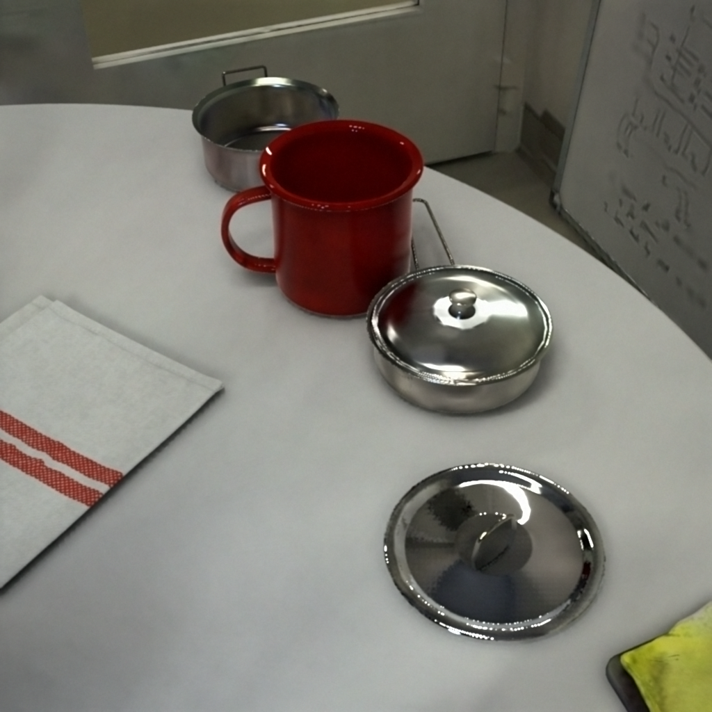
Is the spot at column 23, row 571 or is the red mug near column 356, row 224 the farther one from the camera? the red mug near column 356, row 224
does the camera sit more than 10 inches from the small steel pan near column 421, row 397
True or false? true
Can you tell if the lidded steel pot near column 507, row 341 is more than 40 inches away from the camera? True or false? false
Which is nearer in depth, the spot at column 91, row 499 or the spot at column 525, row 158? the spot at column 91, row 499
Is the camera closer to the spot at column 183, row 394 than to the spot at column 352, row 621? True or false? false
